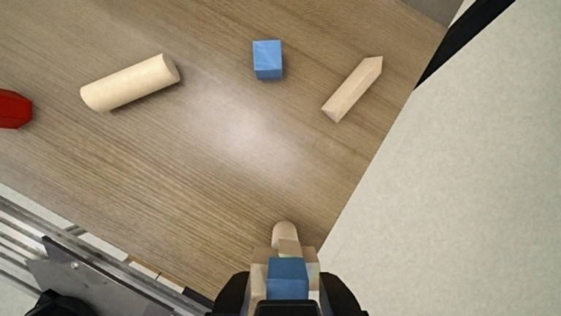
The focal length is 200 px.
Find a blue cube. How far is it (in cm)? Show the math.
Pixel: (272, 64)
Edge pixels: (253, 60), (281, 59)
Apparent size = sqrt((281 - 253)^2 + (60 - 59)^2) = 28 px
Actual size: about 2.9 cm
Depth = focal length * actual size / apparent size = 200 * 2.9 / 28 = 20.7 cm
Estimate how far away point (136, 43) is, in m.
0.242
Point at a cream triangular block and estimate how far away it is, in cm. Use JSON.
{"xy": [341, 105], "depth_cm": 22.4}
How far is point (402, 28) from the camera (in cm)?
24.2
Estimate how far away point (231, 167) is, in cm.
24.8
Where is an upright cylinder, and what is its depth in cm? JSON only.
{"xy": [283, 229], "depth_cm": 22.4}
